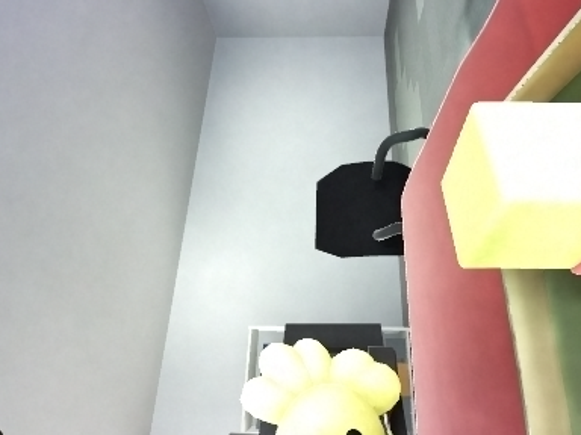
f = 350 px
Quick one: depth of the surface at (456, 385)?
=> 51.9 centimeters.
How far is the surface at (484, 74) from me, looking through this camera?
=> 42.0 centimeters.
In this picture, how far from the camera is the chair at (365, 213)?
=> 158.7 centimeters.
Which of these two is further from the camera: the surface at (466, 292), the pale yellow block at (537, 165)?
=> The surface at (466, 292).
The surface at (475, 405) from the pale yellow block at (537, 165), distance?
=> 43.8 centimeters.
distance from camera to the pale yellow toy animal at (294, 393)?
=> 17.7 centimeters.
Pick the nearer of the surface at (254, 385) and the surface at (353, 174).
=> The surface at (254, 385).
